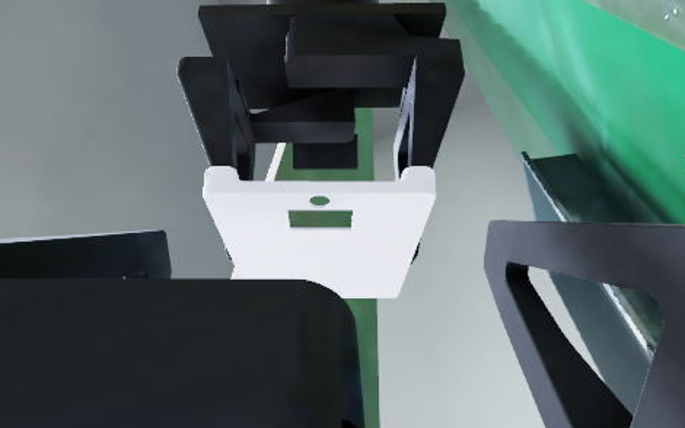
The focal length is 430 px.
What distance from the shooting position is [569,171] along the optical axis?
77.3cm

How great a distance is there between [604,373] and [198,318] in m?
0.943

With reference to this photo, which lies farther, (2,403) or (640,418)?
(640,418)

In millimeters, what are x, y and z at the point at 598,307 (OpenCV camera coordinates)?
(516, 189, 887)

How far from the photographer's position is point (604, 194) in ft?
2.301

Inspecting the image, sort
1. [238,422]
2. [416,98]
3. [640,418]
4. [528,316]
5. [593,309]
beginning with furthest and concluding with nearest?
[593,309], [416,98], [528,316], [640,418], [238,422]

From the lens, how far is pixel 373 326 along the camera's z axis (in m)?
0.764

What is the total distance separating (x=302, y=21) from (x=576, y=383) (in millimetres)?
156

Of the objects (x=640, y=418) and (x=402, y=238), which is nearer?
(x=640, y=418)

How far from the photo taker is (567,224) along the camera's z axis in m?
0.082

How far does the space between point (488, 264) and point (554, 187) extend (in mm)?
708

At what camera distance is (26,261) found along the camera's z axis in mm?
67

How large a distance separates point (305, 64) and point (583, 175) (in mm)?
721

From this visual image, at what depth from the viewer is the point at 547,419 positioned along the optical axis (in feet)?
0.297

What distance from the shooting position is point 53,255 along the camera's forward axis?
0.238 ft

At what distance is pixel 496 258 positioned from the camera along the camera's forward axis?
0.114 m

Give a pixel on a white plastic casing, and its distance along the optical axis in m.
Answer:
(398, 217), 0.134 m

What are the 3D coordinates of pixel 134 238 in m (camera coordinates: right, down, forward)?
(-0.048, 0.006, 0.100)
